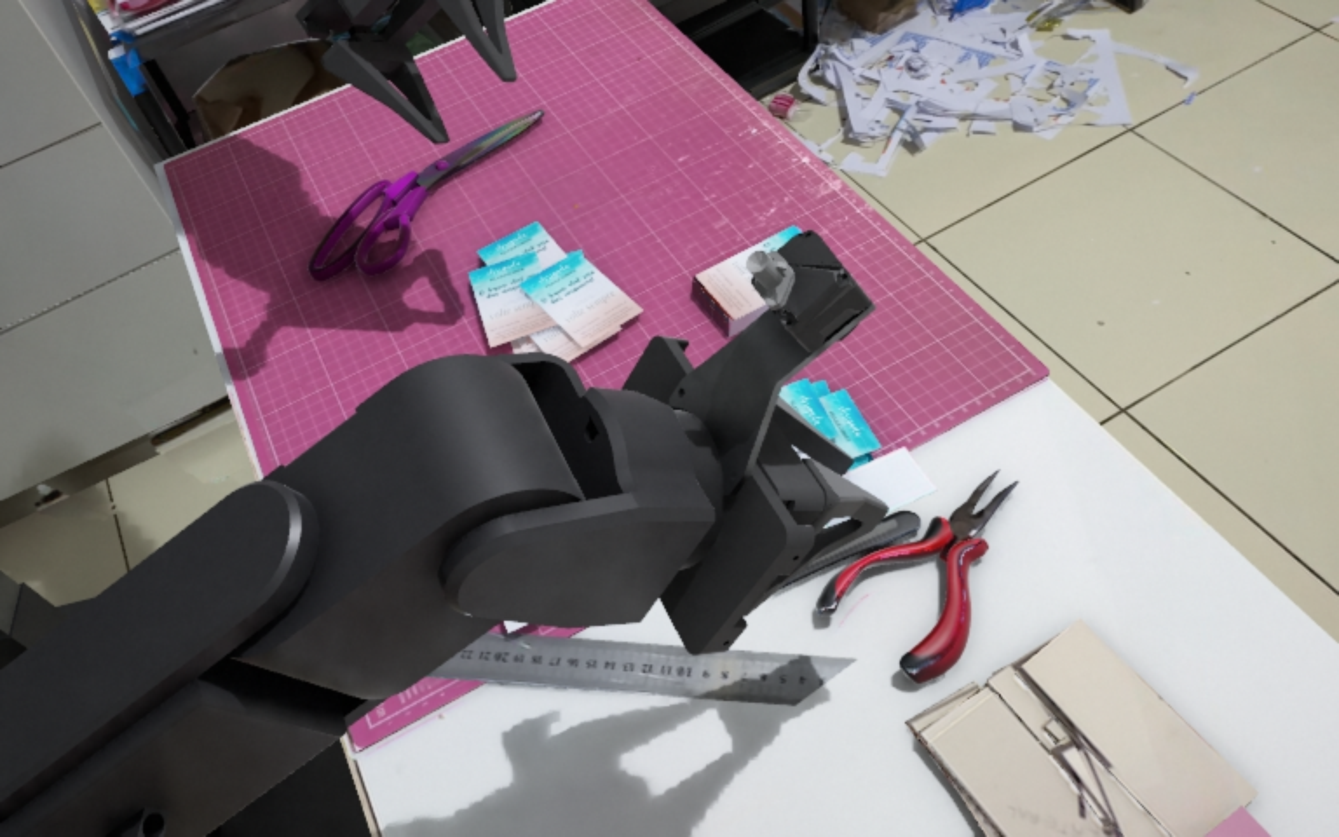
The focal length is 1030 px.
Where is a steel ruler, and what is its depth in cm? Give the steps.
Location: (506, 666)
Edges: (640, 693), (644, 643)
Size in pixels = √((644 − 640)² + (693 − 643)²) = 50 px
True size ≈ 2.7 cm
Depth = focal length × true size ÷ size in pixels = 1030 × 2.7 ÷ 50 = 55.6 cm
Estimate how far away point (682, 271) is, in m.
0.72
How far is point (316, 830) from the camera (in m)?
1.04
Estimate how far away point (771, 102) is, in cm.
204.6
